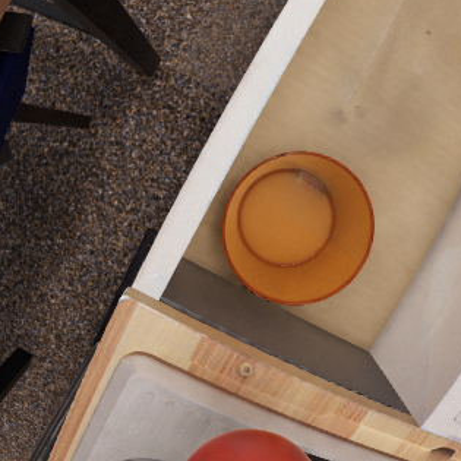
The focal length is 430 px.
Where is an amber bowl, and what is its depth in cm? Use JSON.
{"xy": [268, 237], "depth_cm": 25.6}
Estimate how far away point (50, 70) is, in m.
0.639
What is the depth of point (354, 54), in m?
0.237
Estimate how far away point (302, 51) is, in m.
0.236
